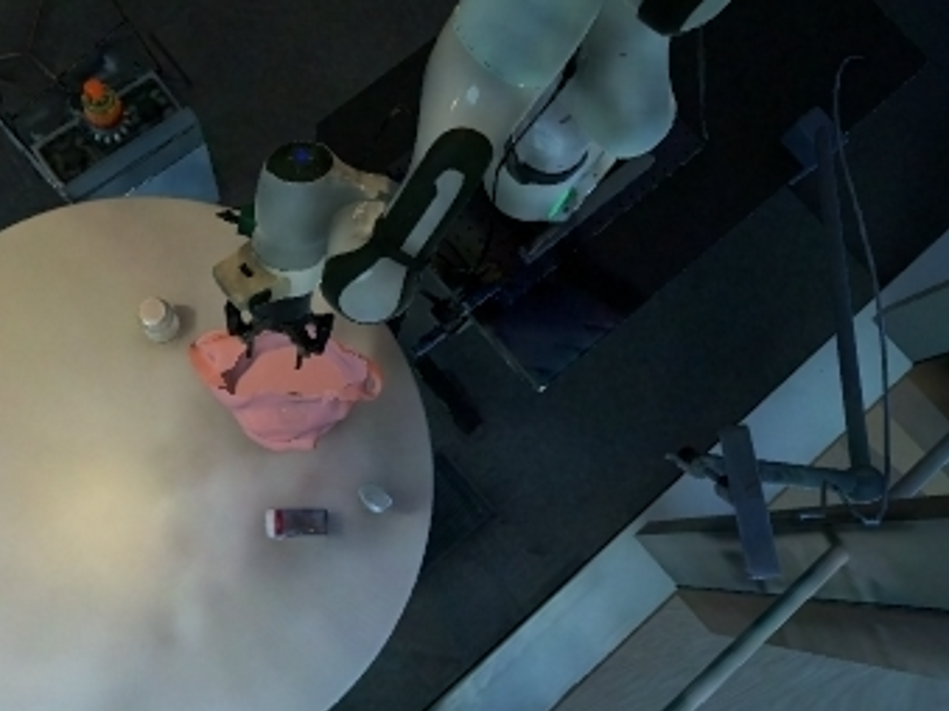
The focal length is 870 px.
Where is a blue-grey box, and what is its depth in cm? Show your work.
Location: (174, 135)
Edge pixels: (34, 163), (201, 127)
Span in the image = sqrt((201 - 34)**2 + (163 - 127)**2) = 171 px
Physical span ~ 42.1 cm
Depth = focal length * physical span / span in the image = 870 * 42.1 / 171 = 214.2 cm
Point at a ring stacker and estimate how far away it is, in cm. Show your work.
Location: (110, 121)
Edge pixels: (106, 87), (106, 142)
Span in the image = 142 - 87 = 55 px
Physical span ~ 13.6 cm
Depth = focal length * physical span / span in the image = 870 * 13.6 / 55 = 215.1 cm
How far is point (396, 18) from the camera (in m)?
2.655
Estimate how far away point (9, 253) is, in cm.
137.6
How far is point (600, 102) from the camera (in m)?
1.023
